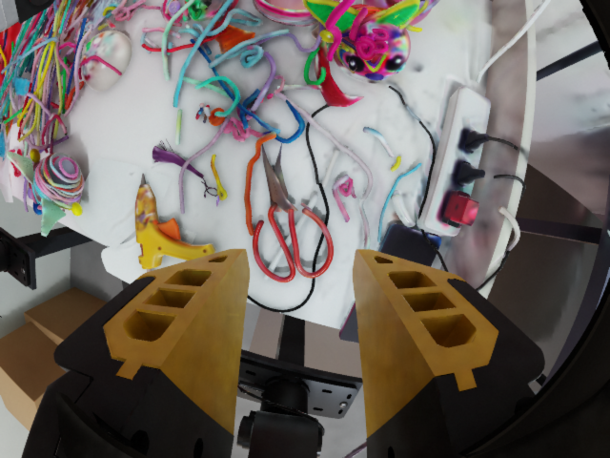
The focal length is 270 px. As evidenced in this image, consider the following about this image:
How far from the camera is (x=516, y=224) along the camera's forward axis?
219mm

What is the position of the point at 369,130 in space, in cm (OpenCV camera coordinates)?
(7.5, -11.5, 30.0)

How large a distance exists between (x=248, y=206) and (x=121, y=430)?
0.972 feet

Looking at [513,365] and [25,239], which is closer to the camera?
[513,365]

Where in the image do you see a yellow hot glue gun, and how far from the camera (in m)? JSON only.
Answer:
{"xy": [163, 236], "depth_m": 0.307}

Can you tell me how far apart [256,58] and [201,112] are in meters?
0.09

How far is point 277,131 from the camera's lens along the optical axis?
290mm

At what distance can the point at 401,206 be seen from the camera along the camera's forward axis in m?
0.31

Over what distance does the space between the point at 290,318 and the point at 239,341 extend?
46.6 centimetres

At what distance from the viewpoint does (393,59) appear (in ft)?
0.76

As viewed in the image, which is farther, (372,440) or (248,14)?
(248,14)

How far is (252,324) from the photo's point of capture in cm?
114.0

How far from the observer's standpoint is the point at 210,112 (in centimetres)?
29.4

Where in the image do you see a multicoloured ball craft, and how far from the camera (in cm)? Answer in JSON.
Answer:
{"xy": [53, 171], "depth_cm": 24.1}

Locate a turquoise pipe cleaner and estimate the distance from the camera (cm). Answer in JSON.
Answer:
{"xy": [198, 86], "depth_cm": 28.7}

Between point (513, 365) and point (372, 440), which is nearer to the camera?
point (513, 365)

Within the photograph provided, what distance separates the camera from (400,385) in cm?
4.9

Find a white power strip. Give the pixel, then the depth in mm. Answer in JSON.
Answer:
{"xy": [476, 110], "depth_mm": 269}

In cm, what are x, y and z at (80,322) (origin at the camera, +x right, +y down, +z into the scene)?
(-101.5, 42.4, 89.2)

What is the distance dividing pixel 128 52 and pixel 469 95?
0.46 meters

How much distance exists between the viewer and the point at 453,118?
27.3cm

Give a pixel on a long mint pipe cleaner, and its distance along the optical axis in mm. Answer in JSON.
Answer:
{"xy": [163, 46], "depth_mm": 270}
